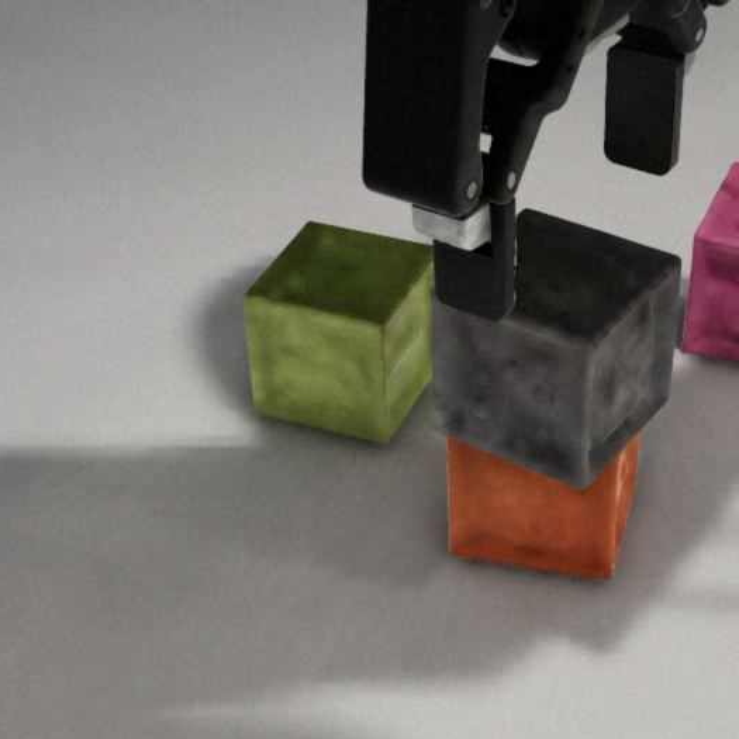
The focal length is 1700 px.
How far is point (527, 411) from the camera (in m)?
0.505
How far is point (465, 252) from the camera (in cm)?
44.3
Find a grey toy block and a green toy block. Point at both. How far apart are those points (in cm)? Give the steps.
Grey toy block: pixel (600, 352), depth ≈ 48.5 cm
Green toy block: pixel (327, 348), depth ≈ 60.0 cm
Difference across the image ≈ 7.6 cm
Depth difference = 60.0 - 48.5 = 11.5 cm
Total distance = √(difference across the image² + depth difference²) = √(7.6² + 11.5²) = 13.8 cm
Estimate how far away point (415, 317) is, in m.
0.618
